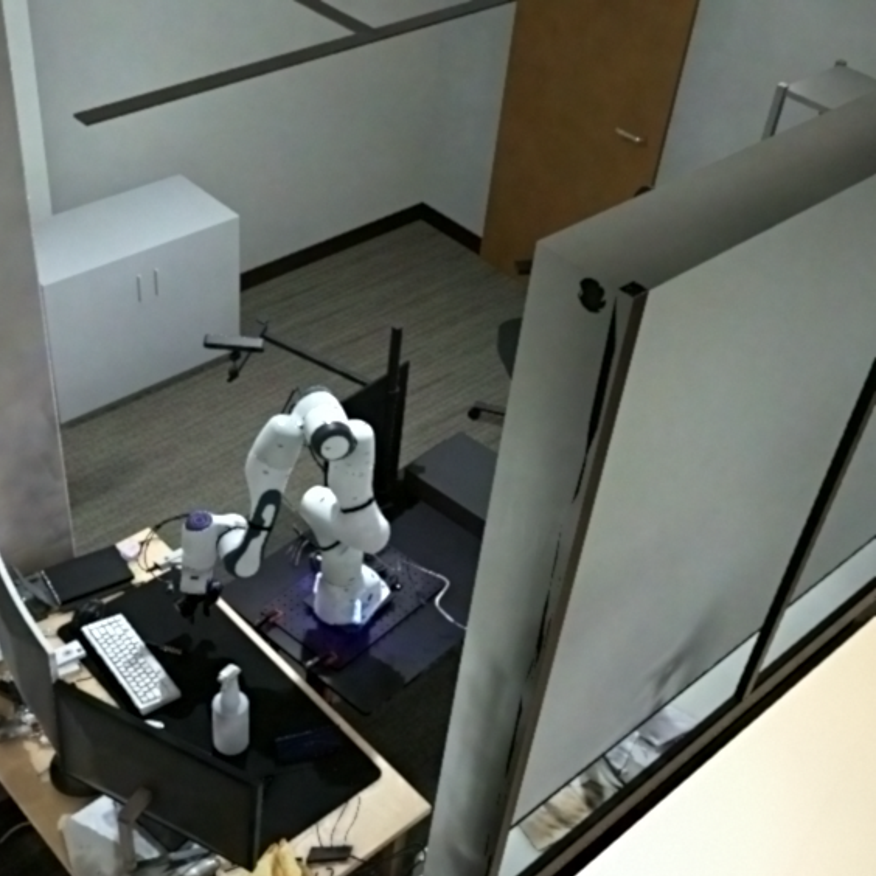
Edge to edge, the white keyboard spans 0.4 feet.
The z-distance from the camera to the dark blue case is 10.1 feet.
